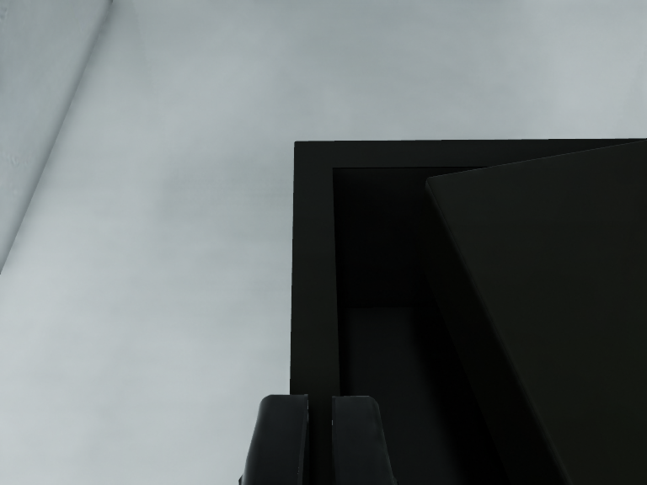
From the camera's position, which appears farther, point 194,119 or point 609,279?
point 194,119

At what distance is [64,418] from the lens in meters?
0.207

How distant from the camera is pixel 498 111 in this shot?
0.292 m

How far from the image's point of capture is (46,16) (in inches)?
10.78

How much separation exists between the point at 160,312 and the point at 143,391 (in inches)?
1.13

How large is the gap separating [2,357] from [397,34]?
0.220 metres

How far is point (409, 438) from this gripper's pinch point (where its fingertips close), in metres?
0.058

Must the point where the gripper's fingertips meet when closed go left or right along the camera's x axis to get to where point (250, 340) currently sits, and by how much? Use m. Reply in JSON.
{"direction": "left", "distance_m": 0.023}

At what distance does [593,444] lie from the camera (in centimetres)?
8.6

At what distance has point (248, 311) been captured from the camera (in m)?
0.230

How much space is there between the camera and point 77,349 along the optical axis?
222 millimetres

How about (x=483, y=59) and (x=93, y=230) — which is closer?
(x=93, y=230)

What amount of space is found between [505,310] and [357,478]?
33mm

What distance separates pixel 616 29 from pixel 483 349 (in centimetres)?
27.7

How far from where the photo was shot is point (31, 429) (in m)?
0.205

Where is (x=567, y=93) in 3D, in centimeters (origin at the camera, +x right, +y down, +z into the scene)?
(10.5, -6.4, 29.9)

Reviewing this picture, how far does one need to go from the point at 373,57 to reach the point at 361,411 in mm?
245

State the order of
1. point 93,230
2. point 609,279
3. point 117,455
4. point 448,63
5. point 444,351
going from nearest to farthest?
point 609,279 → point 444,351 → point 117,455 → point 93,230 → point 448,63

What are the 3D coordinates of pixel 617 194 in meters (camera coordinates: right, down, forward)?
(0.048, -0.008, 0.114)

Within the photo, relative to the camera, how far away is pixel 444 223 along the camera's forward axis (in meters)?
0.111

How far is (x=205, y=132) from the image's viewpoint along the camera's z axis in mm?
286

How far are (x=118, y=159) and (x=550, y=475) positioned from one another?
228mm

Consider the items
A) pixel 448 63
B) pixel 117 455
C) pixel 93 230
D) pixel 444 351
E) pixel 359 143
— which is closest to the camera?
pixel 359 143

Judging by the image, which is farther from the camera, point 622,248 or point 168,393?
point 168,393

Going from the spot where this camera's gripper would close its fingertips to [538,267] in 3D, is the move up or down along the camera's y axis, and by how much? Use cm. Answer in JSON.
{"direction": "up", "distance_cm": 2.9}

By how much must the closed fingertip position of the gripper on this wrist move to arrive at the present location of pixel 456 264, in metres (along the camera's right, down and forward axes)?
(0.021, -0.029, 0.001)

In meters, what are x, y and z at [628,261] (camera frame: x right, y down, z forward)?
(0.046, 0.003, 0.105)
